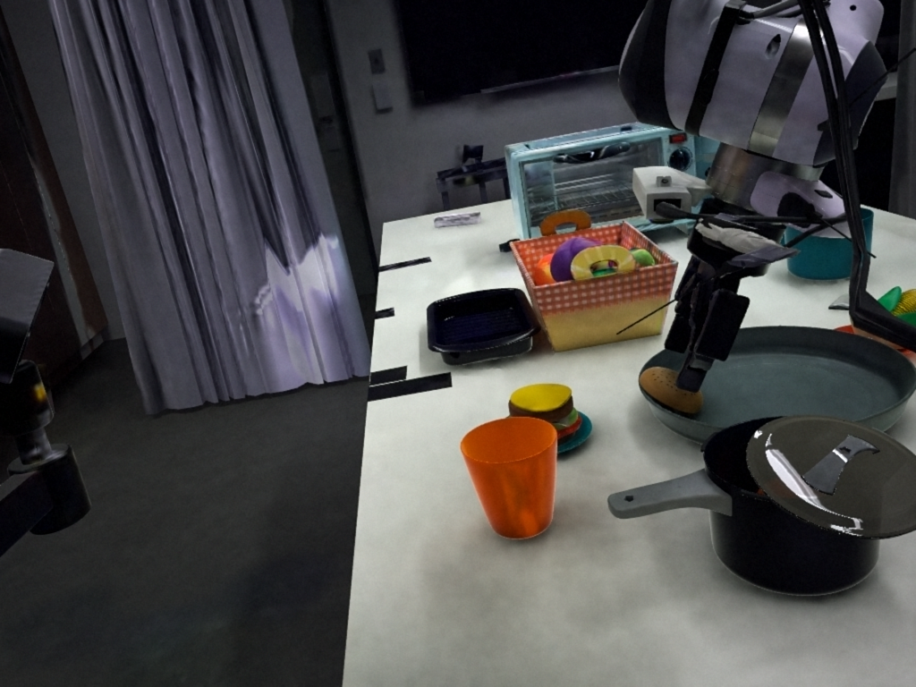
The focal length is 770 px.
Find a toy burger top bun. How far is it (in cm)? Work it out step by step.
Position in the image: (651, 377)
Edge pixels: (645, 371), (701, 408)
Span in pixels = √((701 - 645)² + (408 - 371)²) = 67 px
Real span ≈ 6.4 cm
Depth = focal length × real span / span in pixels = 770 × 6.4 / 67 = 73.6 cm
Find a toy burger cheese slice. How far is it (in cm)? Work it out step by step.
Position in the image: (538, 397)
Edge pixels: (509, 397), (569, 397)
Span in pixels = 569 - 509 = 60 px
Real span ≈ 6.1 cm
Depth = focal length × real span / span in pixels = 770 × 6.1 / 60 = 78.3 cm
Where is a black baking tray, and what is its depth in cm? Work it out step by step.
Position in the image: (487, 335)
Edge pixels: (427, 335), (535, 316)
Span in pixels = √((535 - 427)² + (335 - 316)²) = 110 px
Real span ≈ 14.8 cm
Depth = focal length × real span / span in pixels = 770 × 14.8 / 110 = 103.6 cm
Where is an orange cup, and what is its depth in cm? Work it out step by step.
Position in the image: (518, 464)
Edge pixels: (508, 417), (508, 538)
Span in pixels = 538 - 417 = 121 px
Real span ≈ 10.0 cm
Depth = focal length × real span / span in pixels = 770 × 10.0 / 121 = 63.6 cm
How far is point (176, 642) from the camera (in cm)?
176.3
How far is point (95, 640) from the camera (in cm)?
182.2
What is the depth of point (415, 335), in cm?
115.7
